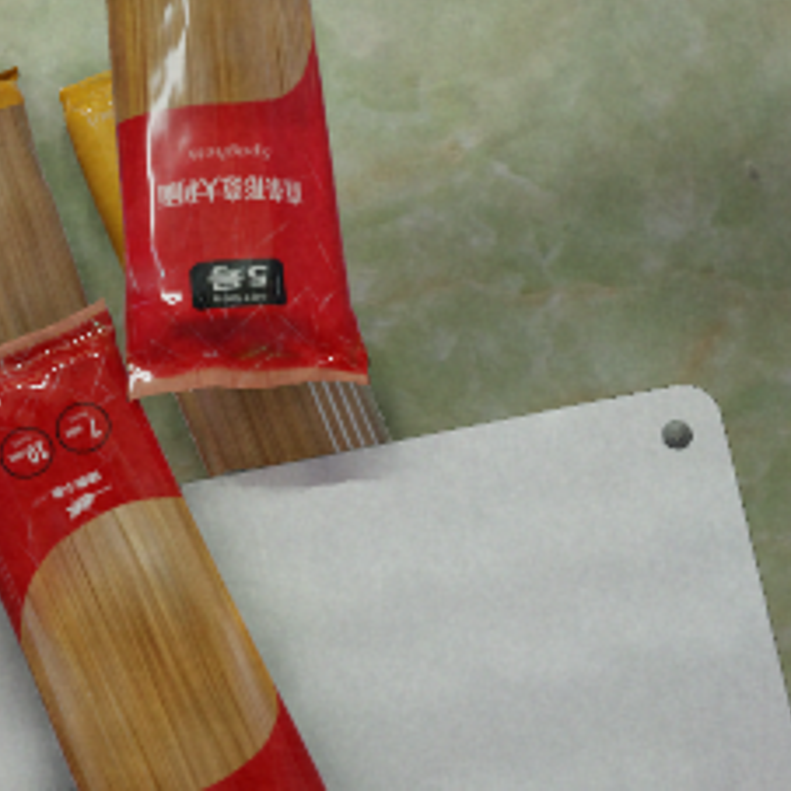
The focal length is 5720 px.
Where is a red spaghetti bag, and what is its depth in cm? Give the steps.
Location: (15, 446)
Opposite edges: (14, 632), (205, 545)
Size in the image = sqrt((205 - 14)^2 + (632 - 545)^2) = 210 px
Physical size: about 8.0 cm
Depth = focal length * physical size / size in the image = 5720 * 8.0 / 210 = 217.9 cm
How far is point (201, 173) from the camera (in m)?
2.213
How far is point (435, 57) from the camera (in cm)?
260.6
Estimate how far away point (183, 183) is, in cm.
221.3
